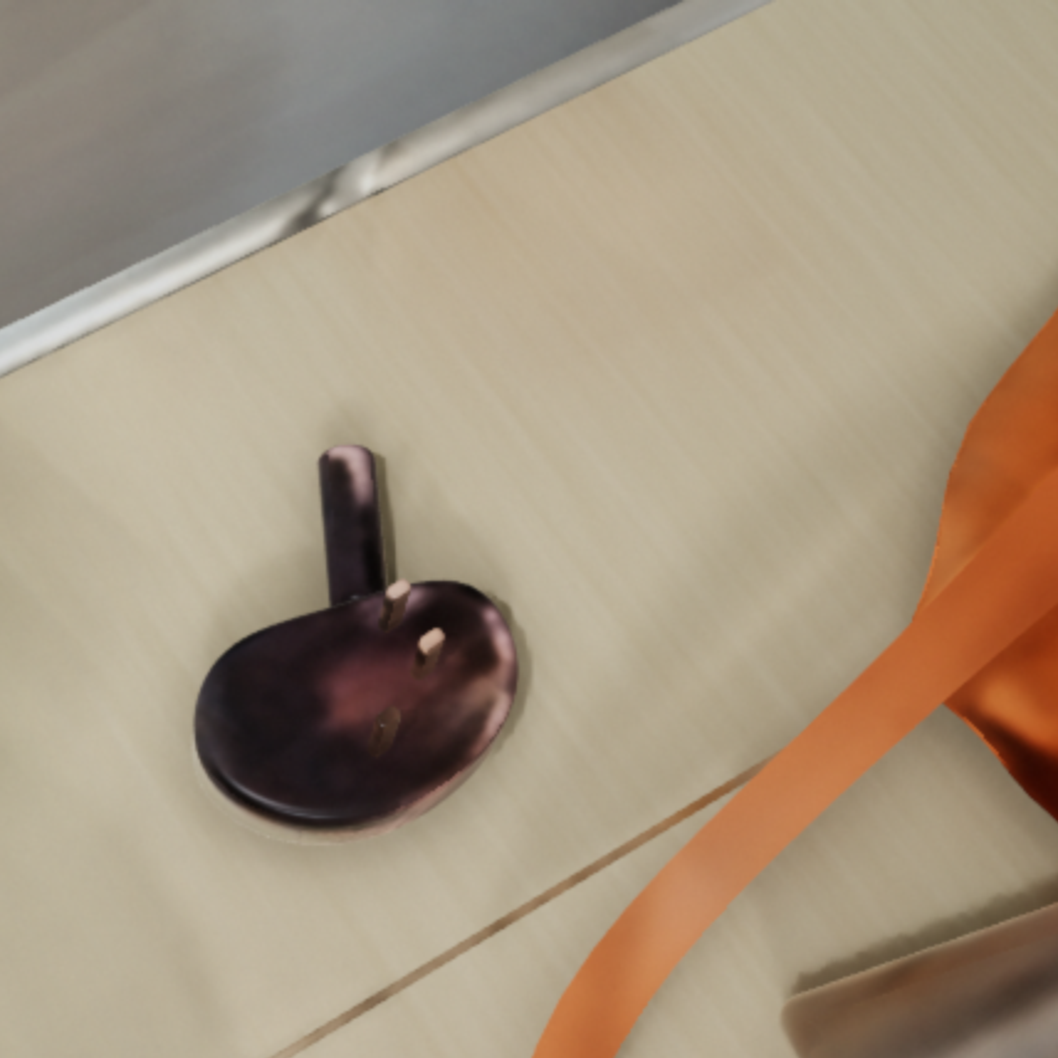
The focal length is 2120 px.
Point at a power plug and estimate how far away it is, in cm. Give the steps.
Pixel: (292, 762)
Edges: (278, 623), (498, 737)
Size in pixels = sqrt((498 - 278)^2 + (737 - 623)^2) = 248 px
Actual size: about 5.0 cm
Depth = focal length * actual size / size in pixels = 2120 * 5.0 / 248 = 42.7 cm
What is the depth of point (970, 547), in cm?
45.9
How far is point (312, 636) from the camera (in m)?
0.434
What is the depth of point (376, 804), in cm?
41.9
